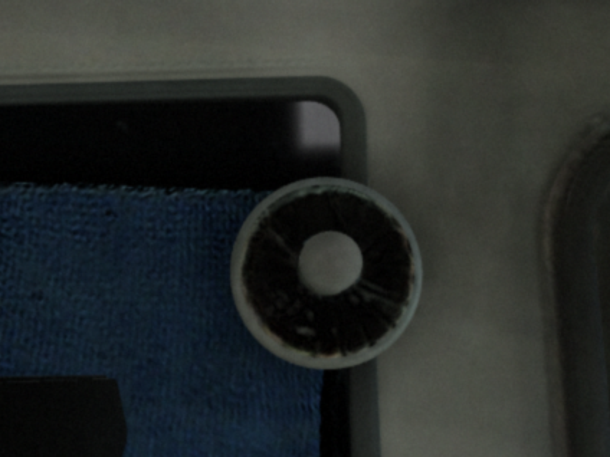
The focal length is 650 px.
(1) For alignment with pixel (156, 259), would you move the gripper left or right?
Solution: left
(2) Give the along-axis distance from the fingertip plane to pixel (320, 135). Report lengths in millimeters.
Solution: 109
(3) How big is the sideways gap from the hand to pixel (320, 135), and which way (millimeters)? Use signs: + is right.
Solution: -5
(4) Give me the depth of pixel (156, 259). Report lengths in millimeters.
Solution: 173
